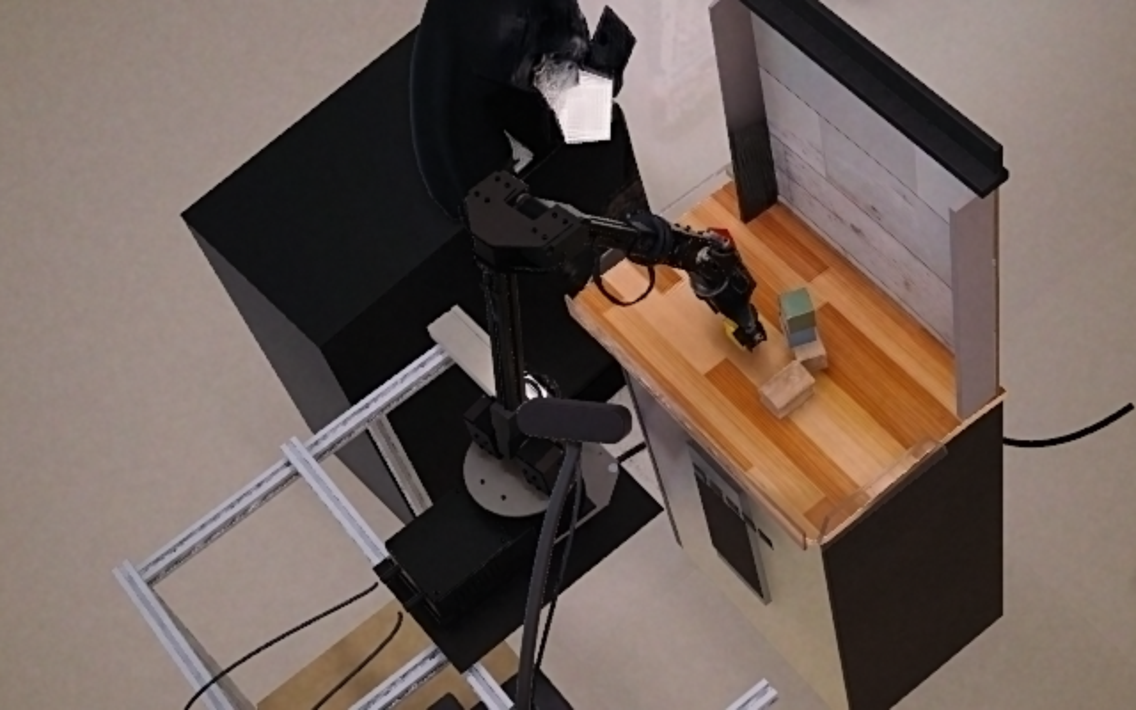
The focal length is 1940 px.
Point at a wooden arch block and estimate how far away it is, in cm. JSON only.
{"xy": [813, 354], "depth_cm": 195.2}
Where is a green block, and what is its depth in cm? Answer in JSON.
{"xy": [794, 309], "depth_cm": 191.4}
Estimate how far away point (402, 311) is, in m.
2.201
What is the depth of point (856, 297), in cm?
201.3
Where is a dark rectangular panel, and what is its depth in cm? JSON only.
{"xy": [742, 538], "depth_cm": 211.7}
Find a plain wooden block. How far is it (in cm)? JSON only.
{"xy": [780, 391], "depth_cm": 193.7}
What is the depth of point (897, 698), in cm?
232.5
